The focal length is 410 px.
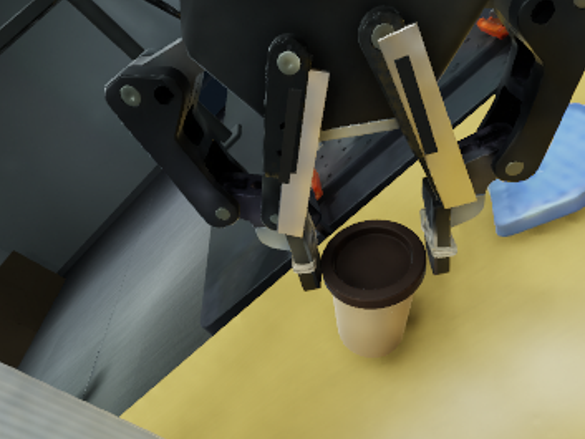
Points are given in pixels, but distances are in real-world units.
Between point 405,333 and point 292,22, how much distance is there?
0.515 ft

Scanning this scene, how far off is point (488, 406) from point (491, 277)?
0.06 metres

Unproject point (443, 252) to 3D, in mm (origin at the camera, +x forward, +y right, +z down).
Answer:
(153, 59, 14)

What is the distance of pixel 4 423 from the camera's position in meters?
0.16

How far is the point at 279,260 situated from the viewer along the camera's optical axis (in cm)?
40.2

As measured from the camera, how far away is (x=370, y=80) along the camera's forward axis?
0.387 ft

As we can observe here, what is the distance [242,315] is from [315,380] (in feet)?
0.40

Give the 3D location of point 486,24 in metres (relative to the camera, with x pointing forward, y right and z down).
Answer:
(0.366, 0.173, -0.167)

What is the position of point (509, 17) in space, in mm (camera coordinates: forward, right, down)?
(110, 58, -52)

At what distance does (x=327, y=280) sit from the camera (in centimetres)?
16.9

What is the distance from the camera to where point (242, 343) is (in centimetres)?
30.9

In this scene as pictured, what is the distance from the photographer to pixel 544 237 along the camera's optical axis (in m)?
0.18

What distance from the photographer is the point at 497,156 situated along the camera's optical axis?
0.422 ft

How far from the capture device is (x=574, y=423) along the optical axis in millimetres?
128

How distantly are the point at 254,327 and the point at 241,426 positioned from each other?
0.260ft

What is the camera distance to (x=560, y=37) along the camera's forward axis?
105mm
